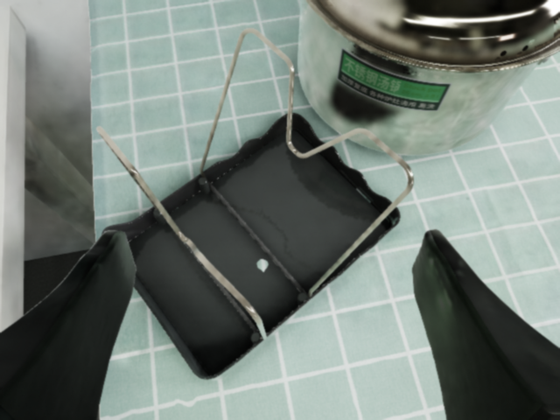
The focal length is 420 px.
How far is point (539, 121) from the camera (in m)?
0.401
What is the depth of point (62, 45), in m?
0.535
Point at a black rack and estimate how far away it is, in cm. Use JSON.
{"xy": [229, 220], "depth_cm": 35.9}
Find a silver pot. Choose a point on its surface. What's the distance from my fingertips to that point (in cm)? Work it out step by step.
Where the fingertips would meet: at (272, 247), depth ≈ 15.0 cm
Silver pot: at (426, 107), depth ≈ 31.4 cm
Ahead = object depth - fingertip depth = 31.4 - 15.0 = 16.4 cm
Right of the fingertips ≈ 11.1 cm
Down from the fingertips ≈ -9.0 cm
Total distance = √(ahead² + right² + down²) = √(16.4² + 11.1² + (-9.0)²) = 21.8 cm
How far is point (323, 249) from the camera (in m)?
0.348
